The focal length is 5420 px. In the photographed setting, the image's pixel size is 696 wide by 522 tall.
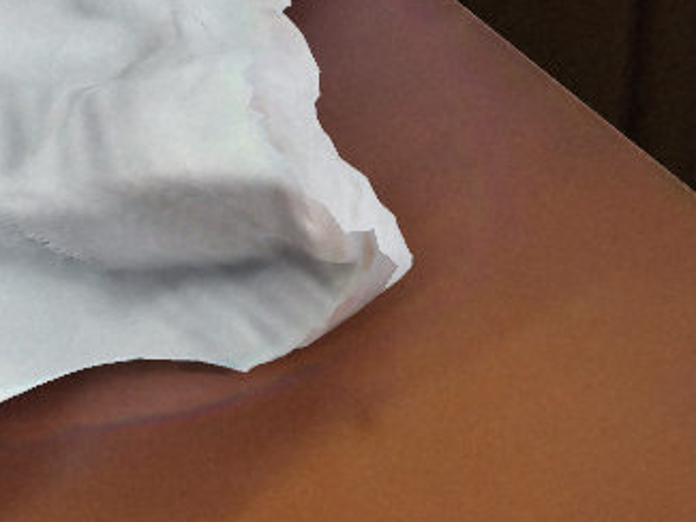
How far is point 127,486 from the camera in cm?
92.4

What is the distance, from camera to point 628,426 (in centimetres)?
93.4

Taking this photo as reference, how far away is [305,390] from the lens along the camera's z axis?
3.083 feet

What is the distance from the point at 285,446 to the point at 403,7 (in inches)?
4.33

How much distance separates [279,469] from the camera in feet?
3.042

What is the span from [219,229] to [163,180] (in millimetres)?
19

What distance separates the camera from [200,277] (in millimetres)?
947

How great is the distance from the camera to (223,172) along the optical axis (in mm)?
916

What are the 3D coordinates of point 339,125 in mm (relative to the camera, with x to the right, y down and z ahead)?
(-2, -25, 984)

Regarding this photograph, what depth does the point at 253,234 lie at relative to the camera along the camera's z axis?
36.68 inches

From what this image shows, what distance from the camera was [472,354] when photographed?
0.946m

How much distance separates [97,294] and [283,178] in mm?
49

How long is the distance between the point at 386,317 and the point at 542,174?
0.148 ft

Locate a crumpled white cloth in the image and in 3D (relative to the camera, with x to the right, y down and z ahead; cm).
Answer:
(41, 178), at (-5.2, -1.4, 91.2)

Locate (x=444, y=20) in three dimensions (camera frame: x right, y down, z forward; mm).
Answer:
(18, -45, 1002)
